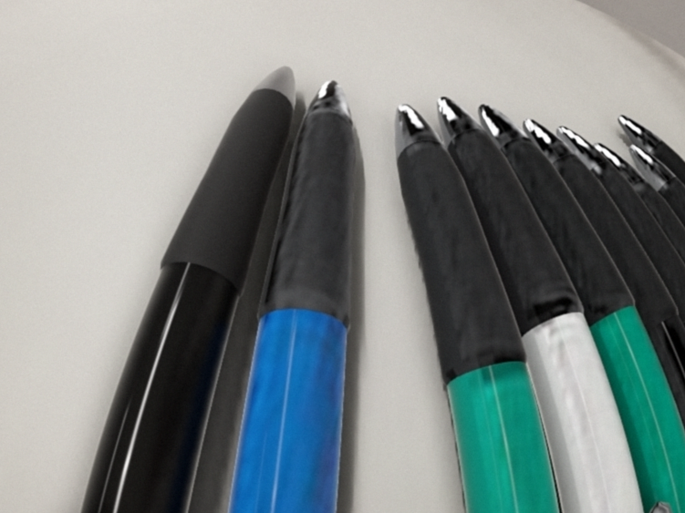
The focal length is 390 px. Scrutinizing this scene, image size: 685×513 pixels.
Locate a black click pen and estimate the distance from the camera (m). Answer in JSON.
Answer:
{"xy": [145, 504], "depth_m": 0.027}

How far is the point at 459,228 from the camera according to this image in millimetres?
52

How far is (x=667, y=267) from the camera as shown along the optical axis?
0.059 metres

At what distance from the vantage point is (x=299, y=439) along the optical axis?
0.033 m

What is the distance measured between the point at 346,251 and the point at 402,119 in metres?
0.034

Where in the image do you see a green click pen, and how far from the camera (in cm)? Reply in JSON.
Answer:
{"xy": [464, 259], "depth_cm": 4.9}

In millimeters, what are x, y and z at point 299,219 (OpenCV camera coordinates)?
(-5, -5, 48)

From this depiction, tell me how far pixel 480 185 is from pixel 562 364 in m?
0.031

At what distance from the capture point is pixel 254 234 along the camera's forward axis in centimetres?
5.0

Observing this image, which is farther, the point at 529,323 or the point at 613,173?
the point at 613,173

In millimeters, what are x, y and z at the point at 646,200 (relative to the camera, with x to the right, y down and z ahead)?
(70, -12, 71)

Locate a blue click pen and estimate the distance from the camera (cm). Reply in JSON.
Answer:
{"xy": [284, 438], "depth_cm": 3.3}

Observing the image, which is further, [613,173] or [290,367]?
[613,173]

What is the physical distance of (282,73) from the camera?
0.071 meters

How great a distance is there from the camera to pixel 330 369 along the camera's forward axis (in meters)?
0.038

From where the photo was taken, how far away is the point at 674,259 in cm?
5.8

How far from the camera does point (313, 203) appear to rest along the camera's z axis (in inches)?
1.95

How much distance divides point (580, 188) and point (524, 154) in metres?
0.013

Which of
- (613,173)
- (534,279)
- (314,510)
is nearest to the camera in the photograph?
(314,510)

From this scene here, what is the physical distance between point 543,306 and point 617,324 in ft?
0.047
